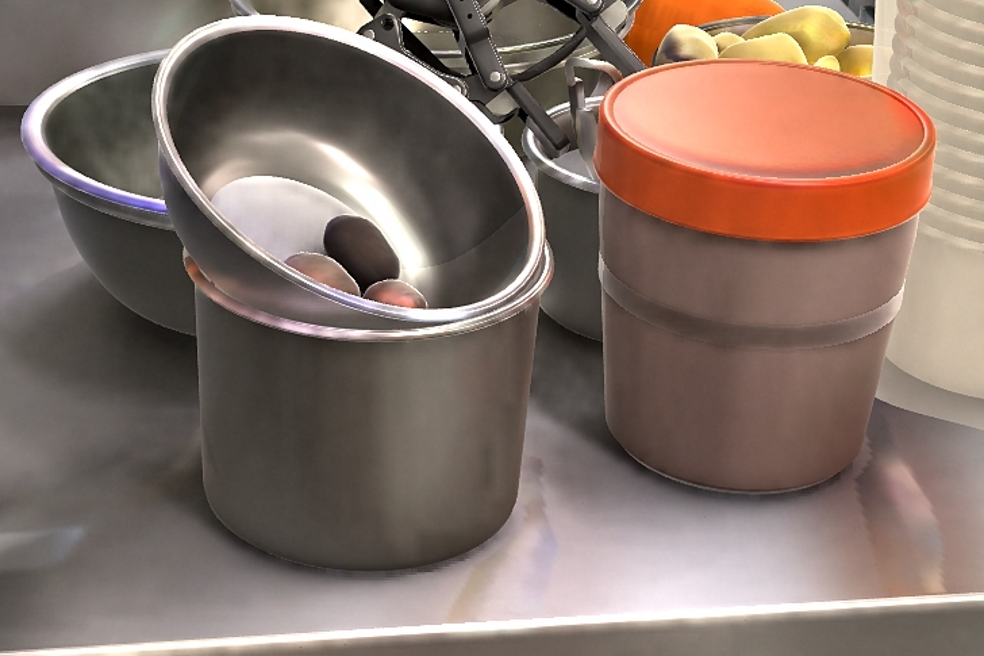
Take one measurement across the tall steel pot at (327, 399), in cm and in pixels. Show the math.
Actual size ≈ 13.6 cm
Edges: (200, 412), (528, 403)
Apparent size = √((528 - 200)² + (412 - 403)²) = 328 px
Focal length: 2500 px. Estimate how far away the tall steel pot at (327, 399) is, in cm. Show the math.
Depth = focal length × actual size / apparent size = 2500 × 13.6 / 328 = 103.7 cm
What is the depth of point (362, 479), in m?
1.00
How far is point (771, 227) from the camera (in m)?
1.01
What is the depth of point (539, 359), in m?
1.20
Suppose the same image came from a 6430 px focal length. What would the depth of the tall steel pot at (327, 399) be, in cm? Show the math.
Depth = focal length × actual size / apparent size = 6430 × 13.6 / 328 = 266.6 cm
